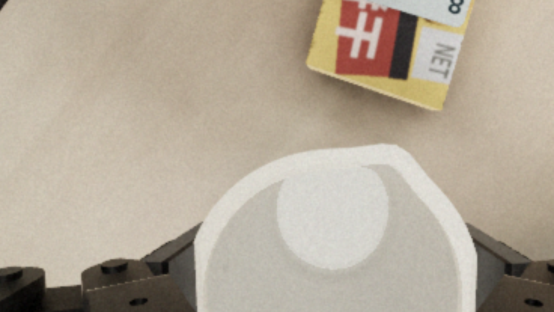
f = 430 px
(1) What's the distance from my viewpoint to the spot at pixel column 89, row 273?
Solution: 3.6 inches
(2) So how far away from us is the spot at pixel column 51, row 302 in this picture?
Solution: 3.6 inches
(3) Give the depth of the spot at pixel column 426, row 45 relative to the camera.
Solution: 6.7 inches
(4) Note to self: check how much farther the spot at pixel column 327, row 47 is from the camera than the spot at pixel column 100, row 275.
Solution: 3.4 inches
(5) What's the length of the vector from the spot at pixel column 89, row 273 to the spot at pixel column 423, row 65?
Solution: 5.6 inches
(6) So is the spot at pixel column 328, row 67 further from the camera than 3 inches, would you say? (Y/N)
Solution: Y
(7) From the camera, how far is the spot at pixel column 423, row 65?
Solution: 6.7 inches
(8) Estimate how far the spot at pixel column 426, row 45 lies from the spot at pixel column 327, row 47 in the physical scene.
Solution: 1.6 inches
